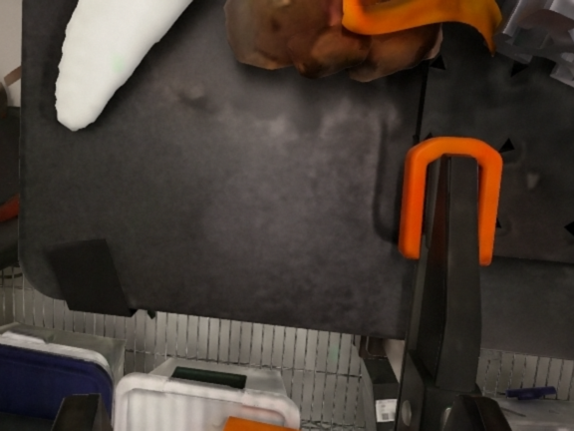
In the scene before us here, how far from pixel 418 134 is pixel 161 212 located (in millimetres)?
100

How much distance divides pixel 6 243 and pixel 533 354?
0.782 m

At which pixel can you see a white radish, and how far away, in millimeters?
(92, 45), 154 millimeters

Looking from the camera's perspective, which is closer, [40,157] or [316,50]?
[316,50]

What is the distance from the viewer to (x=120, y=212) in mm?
178

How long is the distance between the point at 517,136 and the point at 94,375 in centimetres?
66.0

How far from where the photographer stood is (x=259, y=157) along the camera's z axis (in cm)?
17.4

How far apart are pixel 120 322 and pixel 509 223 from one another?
0.971 meters

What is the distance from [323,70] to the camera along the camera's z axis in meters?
0.141

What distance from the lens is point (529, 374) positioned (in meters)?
0.987

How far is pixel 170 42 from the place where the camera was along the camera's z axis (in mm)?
169

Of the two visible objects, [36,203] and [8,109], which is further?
[8,109]

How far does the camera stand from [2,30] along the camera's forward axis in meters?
0.908

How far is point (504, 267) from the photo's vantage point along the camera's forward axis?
17.8cm

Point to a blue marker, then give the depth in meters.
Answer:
(535, 394), 0.825 meters

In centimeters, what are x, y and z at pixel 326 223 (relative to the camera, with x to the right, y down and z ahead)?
(1.5, 0.3, 17.7)

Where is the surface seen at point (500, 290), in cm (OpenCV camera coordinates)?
(8.0, 2.8, 17.9)

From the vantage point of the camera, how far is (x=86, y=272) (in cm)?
18.2

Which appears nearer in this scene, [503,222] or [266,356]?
[503,222]
